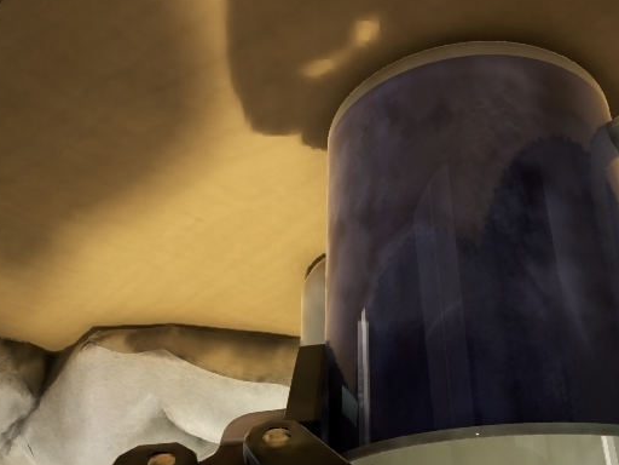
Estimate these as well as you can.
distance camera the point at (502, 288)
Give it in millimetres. Estimated at 120 mm.
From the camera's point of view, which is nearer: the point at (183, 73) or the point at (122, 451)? The point at (183, 73), by the look of it.
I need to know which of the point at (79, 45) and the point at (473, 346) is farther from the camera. The point at (79, 45) lies farther out.
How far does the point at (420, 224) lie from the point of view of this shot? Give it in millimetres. It's 133 mm away.
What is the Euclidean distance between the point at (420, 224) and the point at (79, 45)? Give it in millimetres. Best guess: 91 mm.
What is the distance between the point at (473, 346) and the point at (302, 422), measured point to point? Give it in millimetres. It comes to 34 mm.
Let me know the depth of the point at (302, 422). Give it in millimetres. Its depth is about 120 mm.
